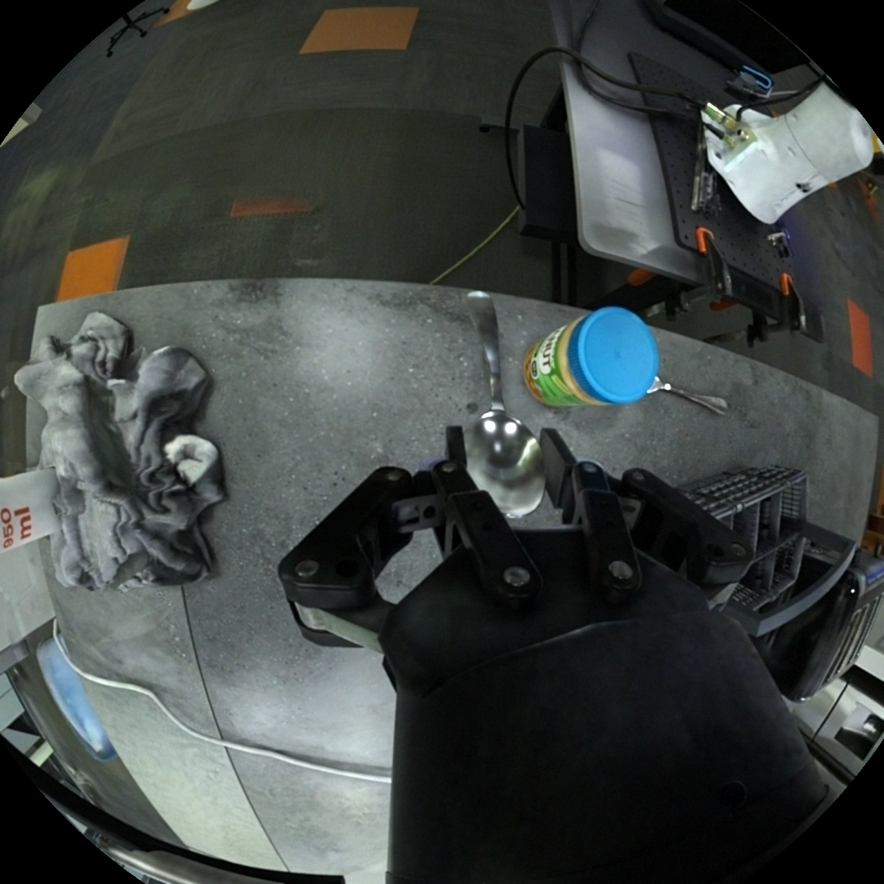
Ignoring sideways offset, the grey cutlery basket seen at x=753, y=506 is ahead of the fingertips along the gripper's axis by 7.8 centimeters.
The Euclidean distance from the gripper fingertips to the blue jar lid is 12.9 centimeters.
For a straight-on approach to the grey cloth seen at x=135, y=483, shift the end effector 32.2 centimeters left and 7.4 centimeters down.
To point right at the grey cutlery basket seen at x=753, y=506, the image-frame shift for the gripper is down.
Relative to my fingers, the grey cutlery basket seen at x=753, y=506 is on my right.
